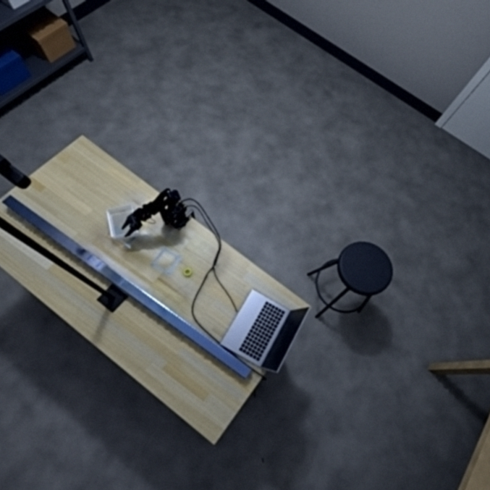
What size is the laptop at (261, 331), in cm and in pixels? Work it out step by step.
True span ~ 30.2 cm
Edge pixels: (247, 360), (277, 302)
Span in pixels = sqrt((277 - 247)**2 + (360 - 302)**2) = 65 px
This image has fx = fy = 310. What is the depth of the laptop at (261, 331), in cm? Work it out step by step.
Distance from the camera = focal length * true span / span in pixels = 310 * 30.2 / 65 = 144.0 cm
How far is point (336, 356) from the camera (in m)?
2.251
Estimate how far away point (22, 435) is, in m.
1.889
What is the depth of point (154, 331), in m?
1.391
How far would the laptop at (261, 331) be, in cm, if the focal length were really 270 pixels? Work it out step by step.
Distance from the camera = focal length * true span / span in pixels = 270 * 30.2 / 65 = 125.4 cm
